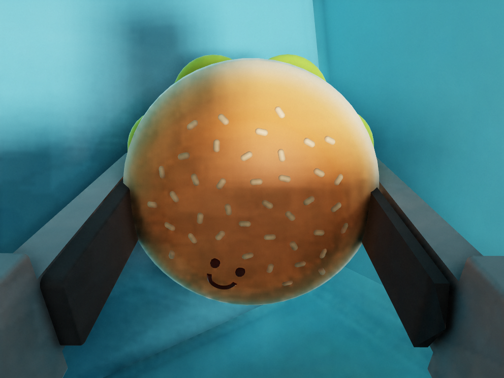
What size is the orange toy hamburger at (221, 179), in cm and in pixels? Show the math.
Physical span ≈ 5.0 cm
Endpoints: (123, 180), (378, 179)
Span in pixels = sqrt((378 - 123)^2 + (180 - 179)^2) = 255 px
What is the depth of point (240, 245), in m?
0.063
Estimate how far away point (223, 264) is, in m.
0.066
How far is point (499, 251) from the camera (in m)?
0.096
